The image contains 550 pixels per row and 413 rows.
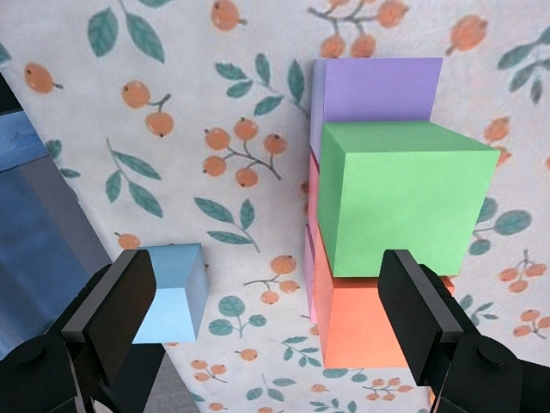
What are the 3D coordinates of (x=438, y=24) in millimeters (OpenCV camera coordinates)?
(127, -141, 229)

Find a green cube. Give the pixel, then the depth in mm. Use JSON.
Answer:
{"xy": [379, 194], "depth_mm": 141}

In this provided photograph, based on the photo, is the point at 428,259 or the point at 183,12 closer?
the point at 428,259

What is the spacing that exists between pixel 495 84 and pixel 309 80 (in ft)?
0.514

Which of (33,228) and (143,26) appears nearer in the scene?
(143,26)

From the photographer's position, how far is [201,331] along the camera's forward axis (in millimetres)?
383

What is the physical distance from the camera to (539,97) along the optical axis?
25.3 centimetres

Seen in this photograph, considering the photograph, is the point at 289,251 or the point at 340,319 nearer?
the point at 340,319

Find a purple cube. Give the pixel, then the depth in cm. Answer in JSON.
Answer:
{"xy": [414, 86], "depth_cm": 18.4}

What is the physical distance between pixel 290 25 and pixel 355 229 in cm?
17.4

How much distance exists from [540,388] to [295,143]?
0.233 m

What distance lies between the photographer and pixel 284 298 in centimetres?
35.8

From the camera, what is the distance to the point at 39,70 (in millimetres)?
241

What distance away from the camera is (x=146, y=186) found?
0.948ft

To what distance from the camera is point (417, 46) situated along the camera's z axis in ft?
0.774

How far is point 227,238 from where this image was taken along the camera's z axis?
0.320m

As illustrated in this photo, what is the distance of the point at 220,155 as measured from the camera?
10.91 inches

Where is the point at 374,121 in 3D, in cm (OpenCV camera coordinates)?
(6.5, -5.6, 19.3)

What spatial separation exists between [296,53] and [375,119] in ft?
0.310
